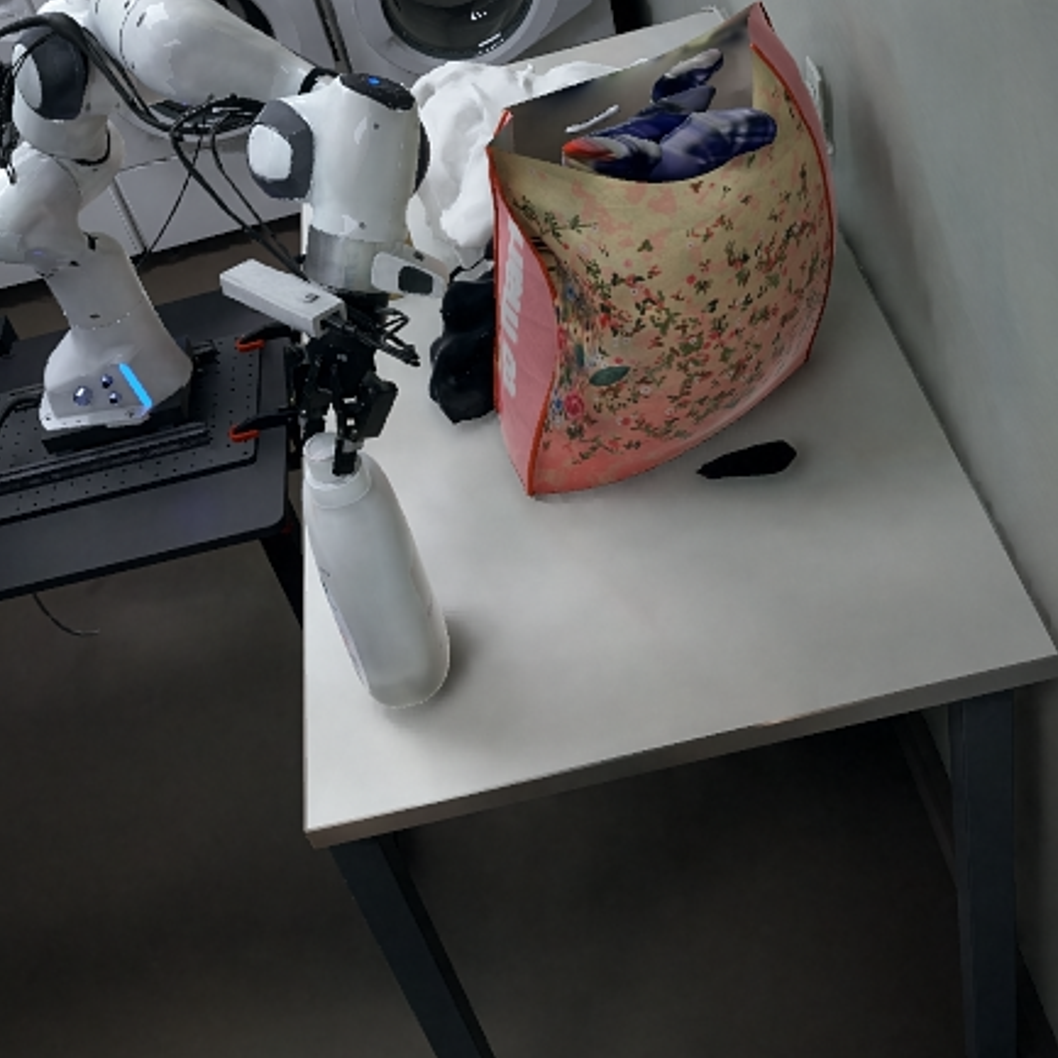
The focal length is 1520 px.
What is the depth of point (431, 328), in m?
2.099
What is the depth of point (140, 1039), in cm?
245.6
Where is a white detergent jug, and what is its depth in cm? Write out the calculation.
Location: (384, 609)
Endpoints: (327, 599), (422, 563)
Span in pixels = √((422 − 327)² + (599 − 563)²) = 102 px
True span ≈ 10.1 cm
Depth = focal length × true span ÷ span in pixels = 1520 × 10.1 ÷ 102 = 150.5 cm
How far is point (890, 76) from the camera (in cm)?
160.2
